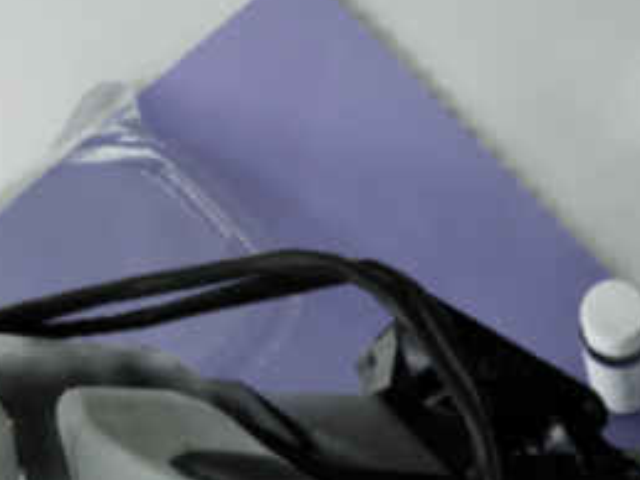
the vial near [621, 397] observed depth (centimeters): 60.1
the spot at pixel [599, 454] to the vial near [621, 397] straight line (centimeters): 14.8
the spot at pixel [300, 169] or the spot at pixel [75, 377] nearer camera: spot at pixel [75, 377]
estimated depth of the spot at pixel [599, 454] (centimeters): 45.6
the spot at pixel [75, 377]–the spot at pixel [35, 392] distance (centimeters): 1.1
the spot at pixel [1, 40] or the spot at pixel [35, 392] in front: spot at pixel [35, 392]
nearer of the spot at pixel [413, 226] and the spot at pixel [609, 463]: spot at pixel [609, 463]
